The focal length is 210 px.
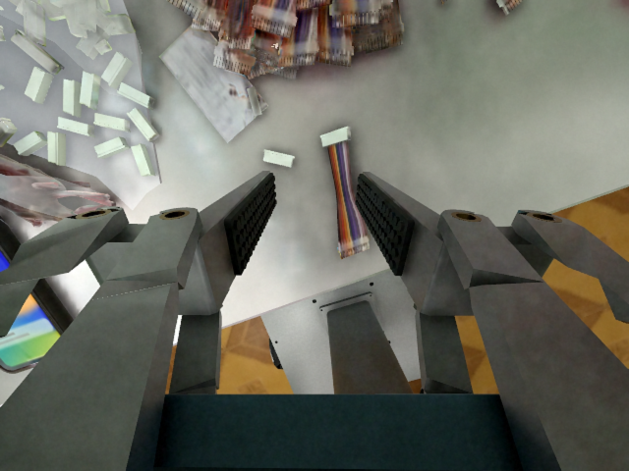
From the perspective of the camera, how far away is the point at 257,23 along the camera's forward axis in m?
0.13

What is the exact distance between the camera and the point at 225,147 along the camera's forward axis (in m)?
0.16

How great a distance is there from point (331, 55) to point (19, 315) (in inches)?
12.30

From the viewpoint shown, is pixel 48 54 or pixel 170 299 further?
pixel 48 54

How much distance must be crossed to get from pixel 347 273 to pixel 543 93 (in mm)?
190

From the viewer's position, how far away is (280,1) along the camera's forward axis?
0.12 meters

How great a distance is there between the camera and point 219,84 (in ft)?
0.48

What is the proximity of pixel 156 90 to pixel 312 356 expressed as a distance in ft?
2.52

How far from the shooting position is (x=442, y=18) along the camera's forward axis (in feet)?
0.46

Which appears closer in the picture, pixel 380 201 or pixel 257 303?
pixel 380 201

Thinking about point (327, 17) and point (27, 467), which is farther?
point (327, 17)

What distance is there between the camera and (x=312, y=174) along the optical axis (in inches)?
6.30

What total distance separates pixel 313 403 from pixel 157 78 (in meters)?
0.21

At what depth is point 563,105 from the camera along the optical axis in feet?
0.49

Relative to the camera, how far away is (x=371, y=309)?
605mm

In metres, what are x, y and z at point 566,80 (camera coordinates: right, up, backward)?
(0.176, 0.108, -0.147)

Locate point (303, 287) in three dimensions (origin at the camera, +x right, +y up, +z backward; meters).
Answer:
(-0.010, -0.045, -0.179)

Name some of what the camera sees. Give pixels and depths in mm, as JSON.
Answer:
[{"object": "multicoloured wire strip", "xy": [348, 209], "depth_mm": 160}, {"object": "white plastic cap", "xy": [286, 162], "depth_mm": 153}, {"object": "whitish rectangular sheet", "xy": [231, 109], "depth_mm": 149}, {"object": "small white block", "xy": [63, 123], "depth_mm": 148}]
